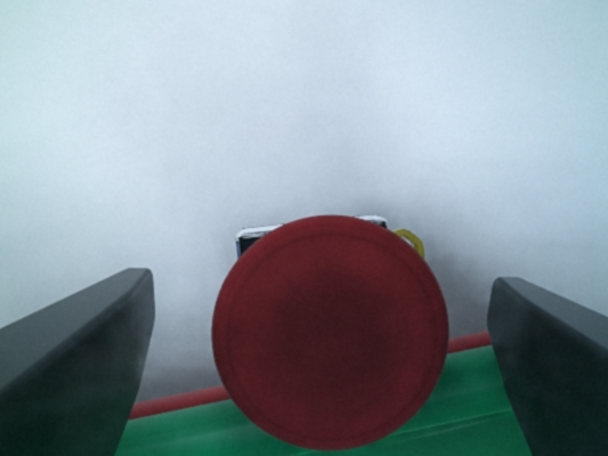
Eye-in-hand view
<question>What's farther from the viewpoint: the spot at pixel x=349, y=26 or the spot at pixel x=533, y=301?
1: the spot at pixel x=533, y=301 2: the spot at pixel x=349, y=26</question>
<answer>2</answer>
<question>The red button at x=369, y=347 — depth?
1: 159 mm 2: 93 mm</question>
<answer>2</answer>
<question>If you measured straight from the red button at x=369, y=347 to the spot at pixel x=525, y=379 with a ruler, what would you get?
1: 55 mm 2: 118 mm 3: 25 mm 4: 255 mm</question>
<answer>3</answer>
<question>the depth at the spot at pixel x=234, y=153?
1: 166 mm 2: 89 mm 3: 310 mm 4: 48 mm</question>
<answer>1</answer>
<question>Compute the depth of the spot at pixel x=15, y=317 in camera coordinates.
1: 93 mm 2: 168 mm 3: 52 mm 4: 301 mm</question>
<answer>2</answer>
